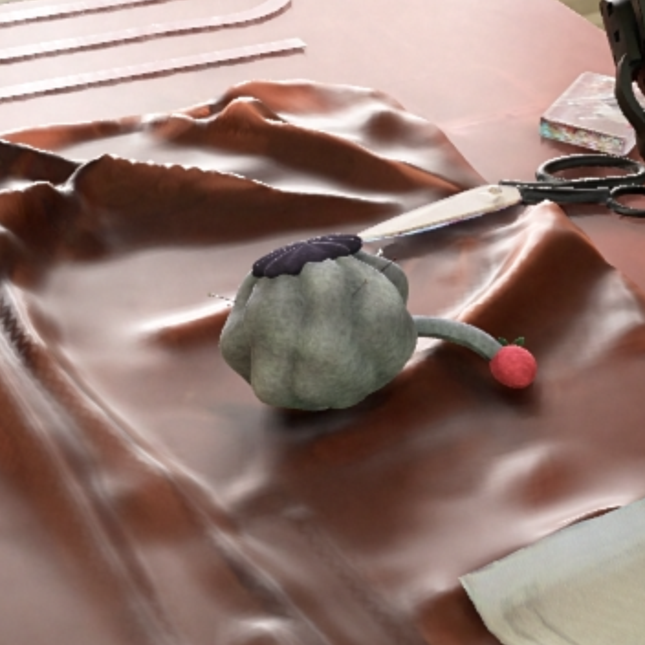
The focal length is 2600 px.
<question>Okay, how far behind the grey pincushion at column 317, row 343 does the black handled scissors at column 405, row 226 sit? Use centimetres. Round it. Say it as you would aloud.</question>
<answer>Twenty centimetres</answer>
<question>Find the depth of the measuring tape at column 270, row 6. Use centimetres. Round it. Say it as you would aloud.</question>
<answer>One hundred sixty-five centimetres</answer>
<question>Tell me the distance from the viewpoint to the point at column 101, row 457. Use centimetres. Round it. Say it as you would aloud.</question>
<answer>One hundred eighteen centimetres</answer>
<question>Check whether the distance from the camera to the point at column 600, row 272 exceeds 100 centimetres. Yes or no?</question>
<answer>Yes</answer>
<question>What depth would a depth sensor at the camera report for the point at column 440, row 204? Use centimetres. Round it. Say it as you would aloud.</question>
<answer>One hundred forty-one centimetres</answer>
<question>What's the camera's distance to the point at column 323, row 387? Use centimetres. Round it. Say it as you would aloud.</question>
<answer>One hundred twenty centimetres</answer>
